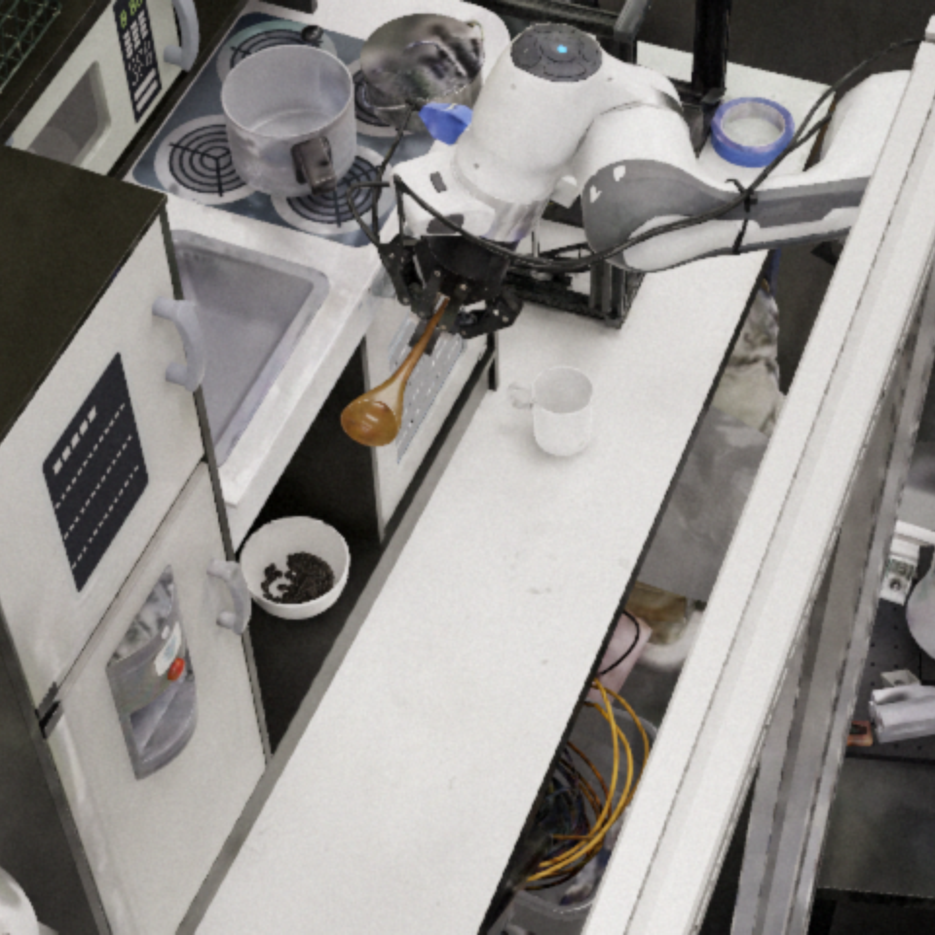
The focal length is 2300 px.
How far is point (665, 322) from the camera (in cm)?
275.0
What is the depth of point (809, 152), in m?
2.903
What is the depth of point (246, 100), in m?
2.225
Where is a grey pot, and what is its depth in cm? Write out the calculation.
Location: (269, 94)
Edges: (288, 45), (288, 196)
Apparent span = 196 − 45 = 151 px
Real span ≈ 14.8 cm
Distance = focal length × real span ÷ apparent span = 2300 × 14.8 ÷ 151 = 225.4 cm
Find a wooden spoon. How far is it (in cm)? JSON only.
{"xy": [374, 423], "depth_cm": 200.9}
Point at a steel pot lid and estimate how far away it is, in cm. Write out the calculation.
Location: (406, 59)
Edges: (360, 56), (485, 56)
Apparent span = 485 − 360 = 125 px
Real span ≈ 12.0 cm
Distance = focal length × real span ÷ apparent span = 2300 × 12.0 ÷ 125 = 220.8 cm
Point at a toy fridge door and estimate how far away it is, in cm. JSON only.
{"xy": [133, 768], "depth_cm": 197.7}
